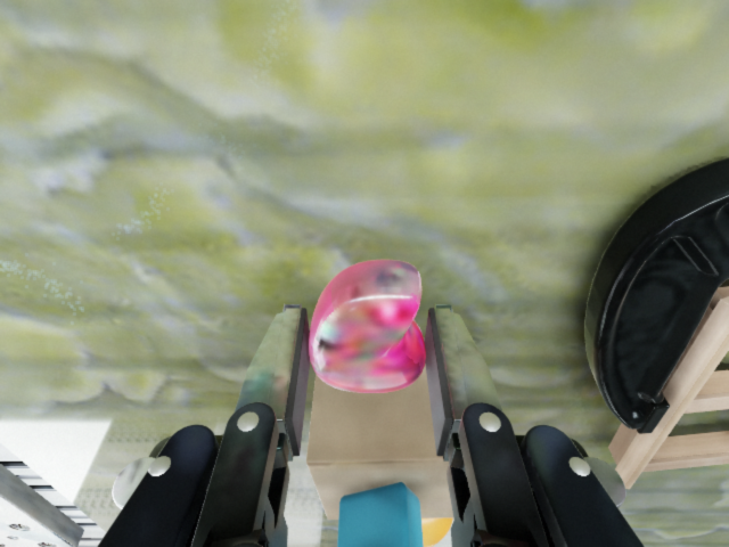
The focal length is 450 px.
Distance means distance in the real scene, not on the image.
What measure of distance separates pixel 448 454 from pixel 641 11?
126 millimetres

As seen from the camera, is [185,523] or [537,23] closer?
[185,523]

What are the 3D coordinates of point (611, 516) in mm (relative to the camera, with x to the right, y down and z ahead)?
(44, 43, 79)

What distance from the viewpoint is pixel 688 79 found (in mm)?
131

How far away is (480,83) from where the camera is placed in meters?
0.132

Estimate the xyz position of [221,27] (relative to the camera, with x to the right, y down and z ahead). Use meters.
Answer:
(-0.040, -0.068, 0.123)

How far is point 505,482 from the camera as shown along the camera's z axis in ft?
0.272

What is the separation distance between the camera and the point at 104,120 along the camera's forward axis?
14.1 centimetres

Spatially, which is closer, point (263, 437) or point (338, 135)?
point (263, 437)

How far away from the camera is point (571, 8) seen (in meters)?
0.119

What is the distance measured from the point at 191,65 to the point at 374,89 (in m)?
0.054

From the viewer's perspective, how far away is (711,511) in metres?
0.354

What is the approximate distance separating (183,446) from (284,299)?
109mm

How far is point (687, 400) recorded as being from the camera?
0.191 m

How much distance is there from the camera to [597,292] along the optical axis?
6.64 inches

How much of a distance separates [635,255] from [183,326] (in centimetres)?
18.8

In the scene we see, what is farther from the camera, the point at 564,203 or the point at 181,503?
the point at 564,203

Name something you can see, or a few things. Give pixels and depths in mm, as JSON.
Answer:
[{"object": "pink rounded blob", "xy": [376, 308], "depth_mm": 104}]
